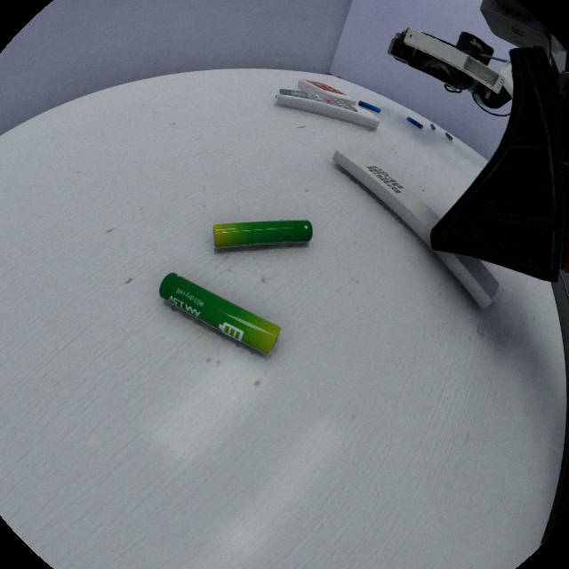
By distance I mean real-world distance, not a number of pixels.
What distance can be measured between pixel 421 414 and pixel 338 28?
1.08 meters

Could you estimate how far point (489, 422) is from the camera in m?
0.08

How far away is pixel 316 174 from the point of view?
0.526 ft

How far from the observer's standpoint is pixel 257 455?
63 mm

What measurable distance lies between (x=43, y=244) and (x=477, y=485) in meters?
0.23

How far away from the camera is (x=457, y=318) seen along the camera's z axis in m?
0.11

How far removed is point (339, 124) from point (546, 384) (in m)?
0.33

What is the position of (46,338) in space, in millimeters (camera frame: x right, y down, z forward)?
(-89, 20, 63)

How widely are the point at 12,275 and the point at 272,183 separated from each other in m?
0.15

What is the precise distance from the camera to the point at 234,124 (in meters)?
0.19

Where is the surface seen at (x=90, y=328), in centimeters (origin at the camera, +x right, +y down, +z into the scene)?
(-7.0, 1.6, 7.2)

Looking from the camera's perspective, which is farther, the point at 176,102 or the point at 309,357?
the point at 176,102

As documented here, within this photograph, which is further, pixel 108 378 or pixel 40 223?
pixel 40 223

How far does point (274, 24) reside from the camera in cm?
41.2

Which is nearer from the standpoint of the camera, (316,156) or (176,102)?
(316,156)

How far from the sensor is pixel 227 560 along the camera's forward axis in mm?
40

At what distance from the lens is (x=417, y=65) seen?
0.27m

